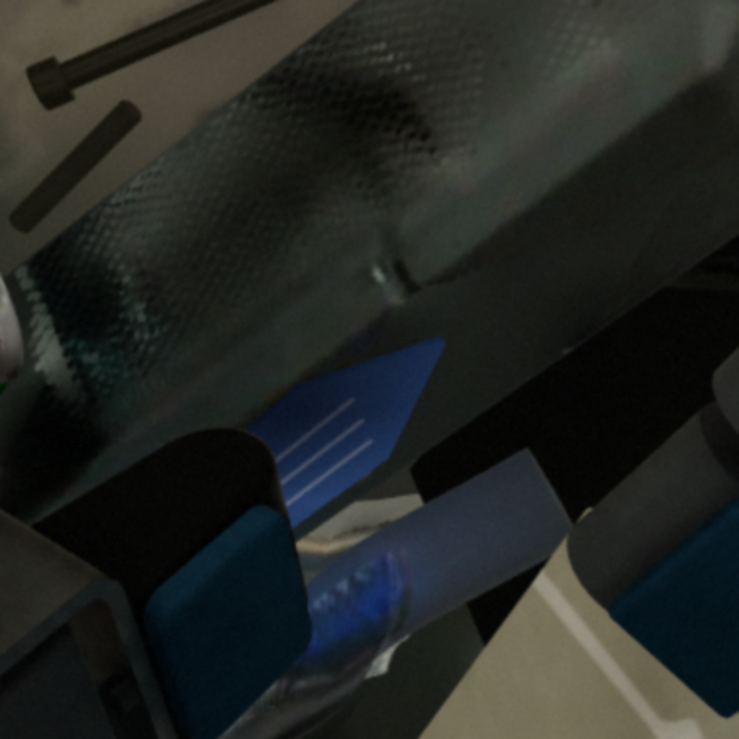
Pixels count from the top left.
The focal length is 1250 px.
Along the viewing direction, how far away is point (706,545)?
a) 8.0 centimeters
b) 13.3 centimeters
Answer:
b) 13.3 centimeters
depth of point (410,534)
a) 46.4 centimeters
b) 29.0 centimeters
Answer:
b) 29.0 centimeters
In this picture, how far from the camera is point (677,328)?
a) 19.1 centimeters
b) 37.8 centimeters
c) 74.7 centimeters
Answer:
b) 37.8 centimeters
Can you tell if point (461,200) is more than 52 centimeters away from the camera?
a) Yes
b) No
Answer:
b) No
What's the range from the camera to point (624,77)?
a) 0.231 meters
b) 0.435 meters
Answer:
a) 0.231 meters
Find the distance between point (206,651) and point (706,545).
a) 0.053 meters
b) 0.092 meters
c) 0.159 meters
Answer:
a) 0.053 meters
